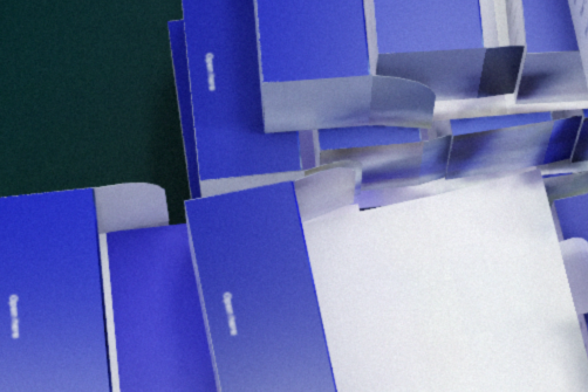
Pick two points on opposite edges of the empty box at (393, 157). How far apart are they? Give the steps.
Real span ≈ 7.7 cm
Edges: (315, 157), (448, 157)
Span in pixels = 448 - 315 = 133 px
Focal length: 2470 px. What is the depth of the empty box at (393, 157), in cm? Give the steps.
Depth = focal length × real span / span in pixels = 2470 × 7.7 / 133 = 143.0 cm
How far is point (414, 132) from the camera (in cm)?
132.4
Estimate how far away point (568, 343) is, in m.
1.267
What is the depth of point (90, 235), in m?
1.214
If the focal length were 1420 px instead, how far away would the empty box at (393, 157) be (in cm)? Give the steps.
Depth = focal length × real span / span in pixels = 1420 × 7.7 / 133 = 82.2 cm
